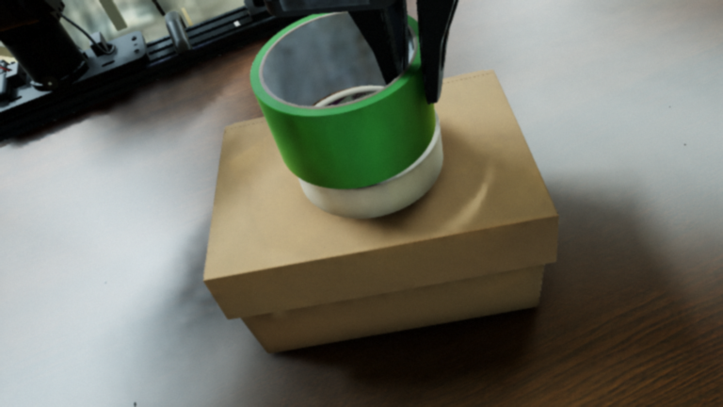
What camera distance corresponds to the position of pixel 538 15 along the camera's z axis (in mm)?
567

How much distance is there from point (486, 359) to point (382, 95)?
195mm

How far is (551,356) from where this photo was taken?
1.077 feet

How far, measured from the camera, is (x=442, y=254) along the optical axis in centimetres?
28.7

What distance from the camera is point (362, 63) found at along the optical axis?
1.001 ft

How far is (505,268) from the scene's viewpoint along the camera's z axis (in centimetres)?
29.9

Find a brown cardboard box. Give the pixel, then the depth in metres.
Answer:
(314,290), 0.301 metres

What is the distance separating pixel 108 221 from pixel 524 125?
39.2 centimetres

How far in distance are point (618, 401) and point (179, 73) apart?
56.6 centimetres

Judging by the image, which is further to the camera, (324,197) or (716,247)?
(716,247)

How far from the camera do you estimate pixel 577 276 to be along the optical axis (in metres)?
0.36

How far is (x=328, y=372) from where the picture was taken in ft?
1.15

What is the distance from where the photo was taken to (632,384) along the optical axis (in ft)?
1.01

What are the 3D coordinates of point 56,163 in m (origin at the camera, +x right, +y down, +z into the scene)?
(-0.330, -0.043, 0.562)

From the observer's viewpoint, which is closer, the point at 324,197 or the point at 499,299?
the point at 324,197

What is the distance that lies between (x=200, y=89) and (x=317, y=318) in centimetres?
37.0

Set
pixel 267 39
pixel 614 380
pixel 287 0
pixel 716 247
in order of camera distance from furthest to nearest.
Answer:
pixel 267 39, pixel 716 247, pixel 614 380, pixel 287 0

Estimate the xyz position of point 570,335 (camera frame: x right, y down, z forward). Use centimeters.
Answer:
(13.4, 8.5, 33.4)
